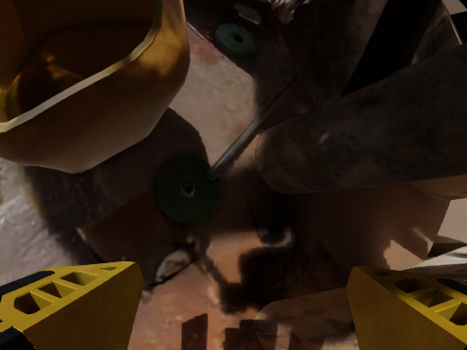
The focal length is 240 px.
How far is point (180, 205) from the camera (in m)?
0.245
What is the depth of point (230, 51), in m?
0.324
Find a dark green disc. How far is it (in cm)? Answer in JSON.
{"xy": [248, 42], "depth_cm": 34.5}
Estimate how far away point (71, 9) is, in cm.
13.4
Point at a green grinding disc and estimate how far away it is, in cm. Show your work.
Pixel: (198, 208)
Endpoints: (187, 154), (187, 224)
Size in pixels = 224 - 154 = 70 px
Physical size ≈ 7.5 cm
Depth = focal length · physical size / size in pixels = 240 · 7.5 / 70 = 25.7 cm
